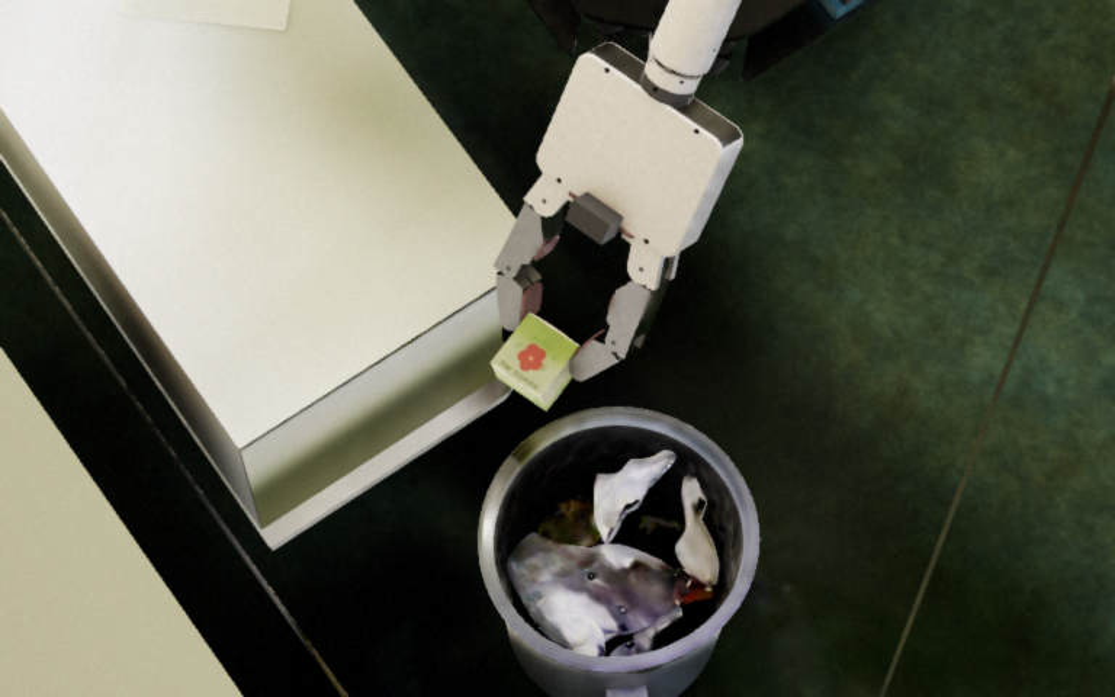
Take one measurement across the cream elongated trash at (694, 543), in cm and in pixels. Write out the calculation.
Physical size ≈ 10.4 cm
Edge pixels: (682, 482), (702, 582)
Apparent size = sqrt((702 - 682)^2 + (582 - 482)^2) = 102 px
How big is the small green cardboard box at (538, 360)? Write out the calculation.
Physical size ≈ 6.8 cm
Edge pixels: (508, 338), (567, 383)
Apparent size = sqrt((567 - 508)^2 + (383 - 338)^2) = 74 px
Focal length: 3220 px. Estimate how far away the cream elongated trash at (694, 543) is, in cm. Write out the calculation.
Distance = focal length * physical size / apparent size = 3220 * 10.4 / 102 = 328.3 cm
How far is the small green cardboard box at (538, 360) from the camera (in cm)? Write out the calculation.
Distance = focal length * physical size / apparent size = 3220 * 6.8 / 74 = 295.9 cm
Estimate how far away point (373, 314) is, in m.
2.96
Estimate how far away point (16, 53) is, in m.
3.06
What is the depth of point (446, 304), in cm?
296.8
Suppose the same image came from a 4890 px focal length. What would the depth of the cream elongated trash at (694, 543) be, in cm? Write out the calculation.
Distance = focal length * physical size / apparent size = 4890 * 10.4 / 102 = 498.6 cm
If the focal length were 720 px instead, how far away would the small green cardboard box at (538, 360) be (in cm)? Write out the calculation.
Distance = focal length * physical size / apparent size = 720 * 6.8 / 74 = 66.2 cm
